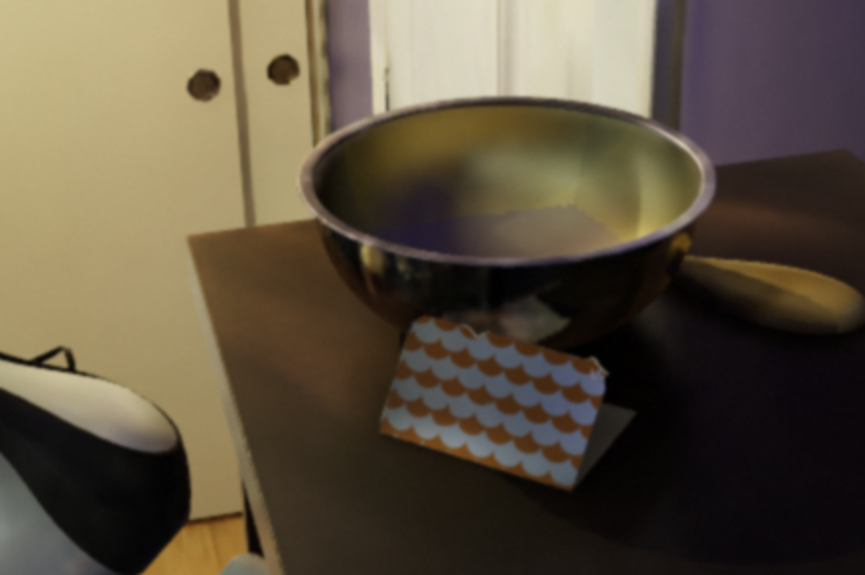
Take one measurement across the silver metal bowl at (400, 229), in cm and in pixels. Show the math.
Physical span ≈ 17.9 cm
Edge pixels: (299, 193), (691, 240)
Apparent span = sqrt((691 - 299)^2 + (240 - 193)^2) = 395 px
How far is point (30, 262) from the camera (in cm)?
277.7
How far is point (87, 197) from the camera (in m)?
2.751
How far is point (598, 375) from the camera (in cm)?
63.6
